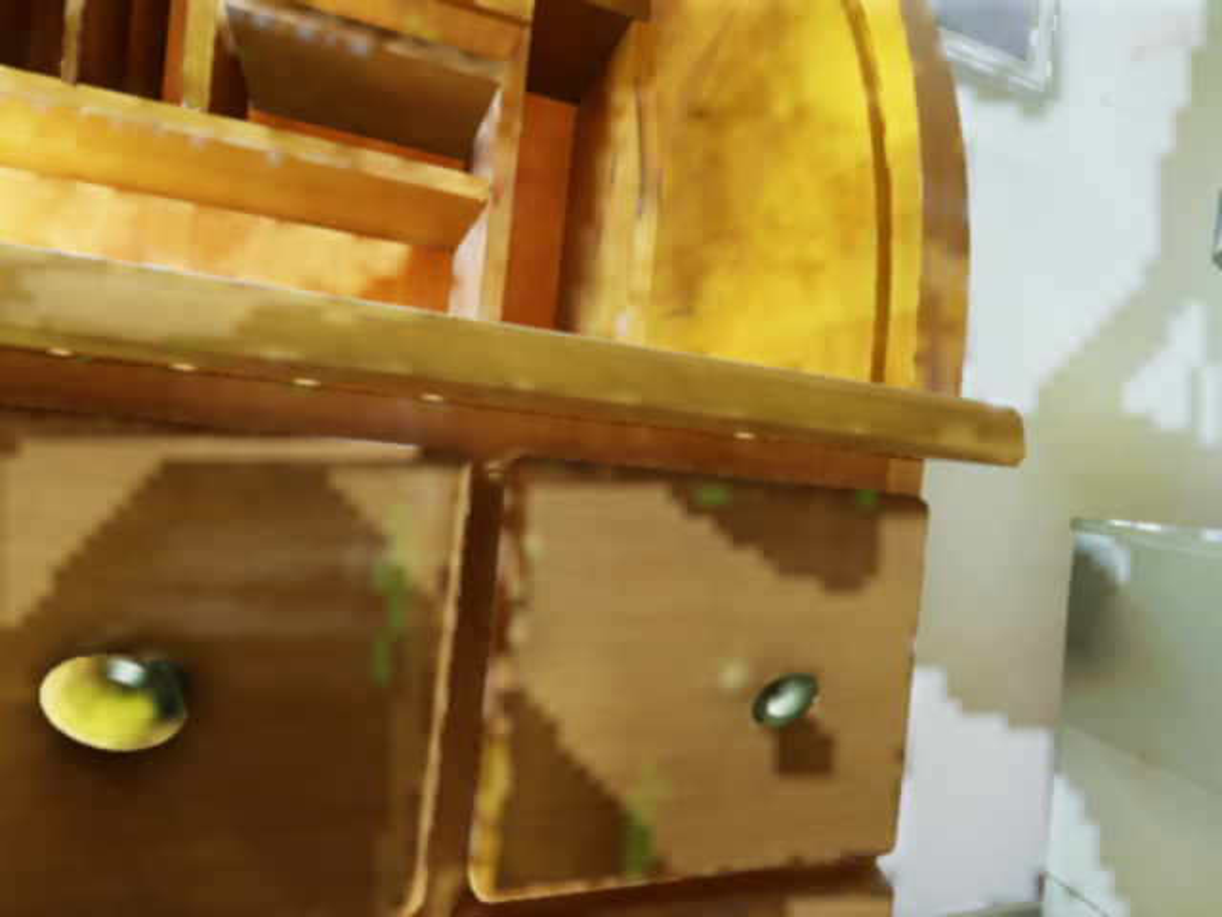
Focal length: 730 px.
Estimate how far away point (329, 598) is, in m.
0.208
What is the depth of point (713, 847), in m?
0.256
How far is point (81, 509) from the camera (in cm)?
18.7
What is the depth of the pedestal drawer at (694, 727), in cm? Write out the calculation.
True span ≈ 14.0 cm
Edge pixels: (679, 880), (719, 476)
Span in pixels = √((719 - 679)² + (880 - 476)²) = 406 px
Depth = focal length · true span / span in pixels = 730 · 14.0 / 406 = 25.2 cm
